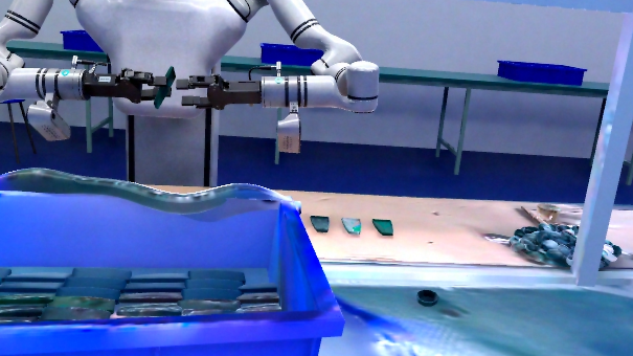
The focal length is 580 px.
Query: How far does the dark green rectangular slab at 156,103 lie from the point of view of this shot?
Result: 103.4 cm
Query: Between pixel 113,19 and pixel 292,318, which is further from where the shot was taken?
Result: pixel 113,19
Query: How far apart, point to point, are the dark green rectangular slab at 156,103 and pixel 611,257?
Result: 85.5 cm
Query: For the log: distance between pixel 258,314 and pixel 12,220?
Result: 49.8 cm
Query: Distance from camera to pixel 314,272: does it exceed 40 cm?
Result: yes
Query: How much further from the camera does pixel 611,257 appear to be than pixel 258,314?
Result: 51.0 cm
